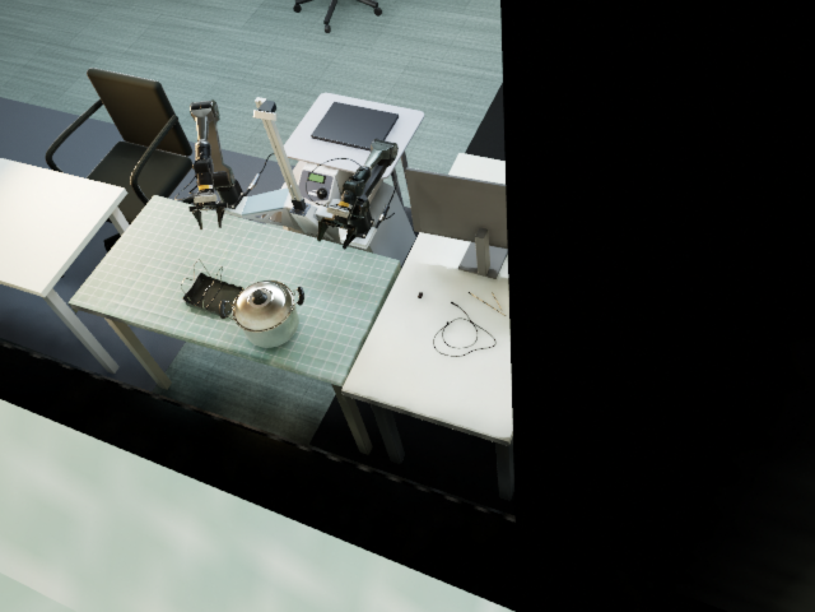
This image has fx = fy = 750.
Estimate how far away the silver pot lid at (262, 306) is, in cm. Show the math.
Real size ~ 20.6 cm
Edge pixels: (234, 306), (292, 306)
Apparent size = 292 - 234 = 58 px
Distance from the camera = focal length * real size / apparent size = 750 * 20.6 / 58 = 266.4 cm
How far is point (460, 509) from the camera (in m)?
3.073
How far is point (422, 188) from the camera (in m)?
2.610
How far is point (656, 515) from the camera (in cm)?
232.2
